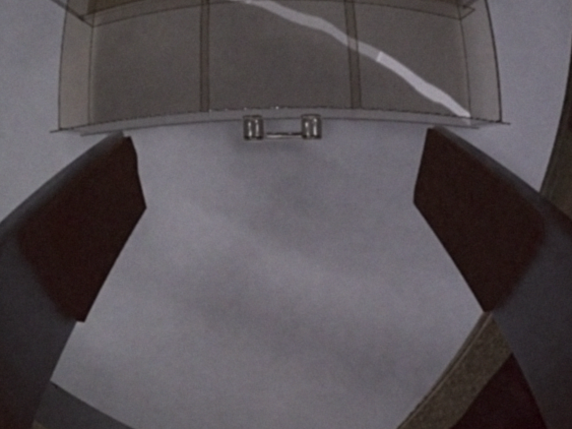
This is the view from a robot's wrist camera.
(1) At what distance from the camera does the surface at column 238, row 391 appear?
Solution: approx. 17.2 cm
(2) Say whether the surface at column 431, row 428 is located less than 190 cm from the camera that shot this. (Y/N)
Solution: Y
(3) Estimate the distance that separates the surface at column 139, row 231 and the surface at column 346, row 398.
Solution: approx. 16.5 cm
